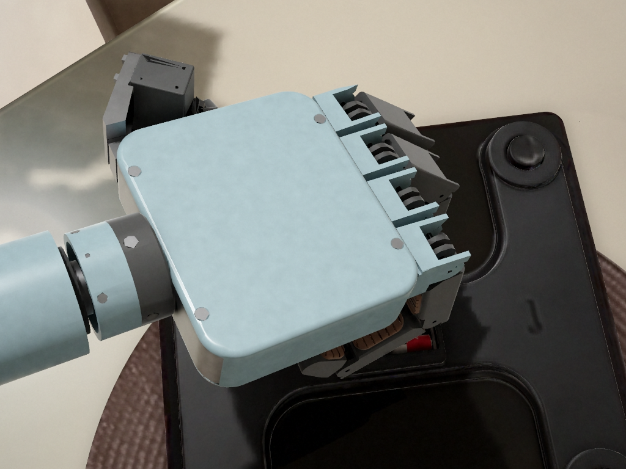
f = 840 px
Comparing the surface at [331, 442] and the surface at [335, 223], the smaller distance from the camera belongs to the surface at [335, 223].
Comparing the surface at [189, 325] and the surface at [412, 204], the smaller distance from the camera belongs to the surface at [189, 325].
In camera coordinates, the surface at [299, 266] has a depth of 31.4 cm.
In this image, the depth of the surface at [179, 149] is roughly 33.4 cm.
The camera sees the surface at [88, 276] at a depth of 29.2 cm.
